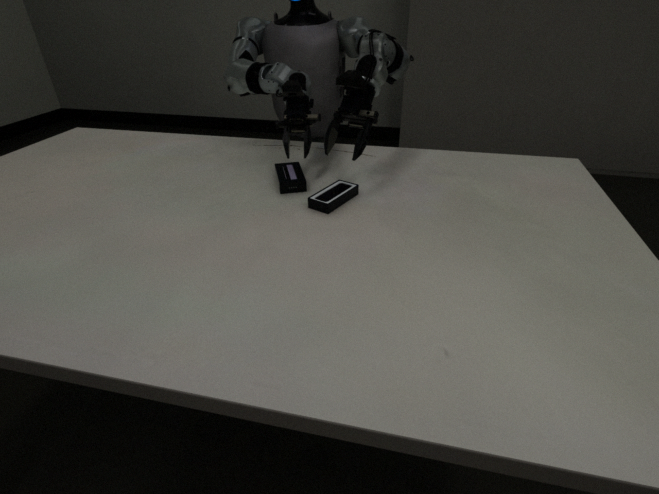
how much behind the black box lid at column 287, row 178 is the point at column 68, row 474
a: 12 in
b: 7 in
c: 34 in
d: 20 in
Answer: a
At what distance from the camera does the point at column 139, row 489 appear?
a: 109 in
b: 68 in
c: 27 in
d: 43 in
Answer: d
Check whether the distance from the camera to the point at column 280, row 164 exceeds 50 in.
a: Yes
b: No
Answer: b
